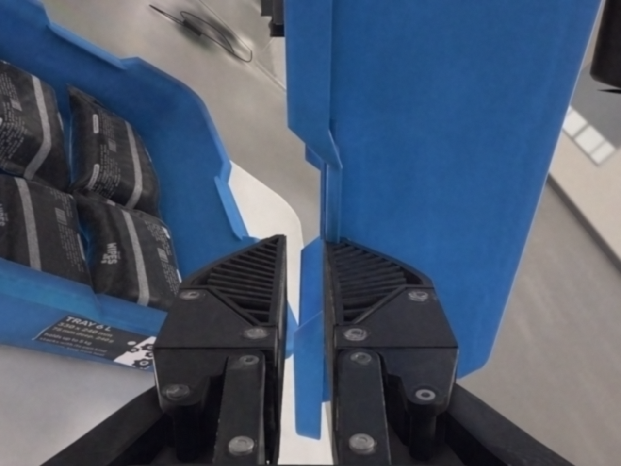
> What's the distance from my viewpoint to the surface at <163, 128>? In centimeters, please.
63.0 centimeters
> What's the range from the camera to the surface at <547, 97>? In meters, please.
0.177 meters
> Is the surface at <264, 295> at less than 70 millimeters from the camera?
nope
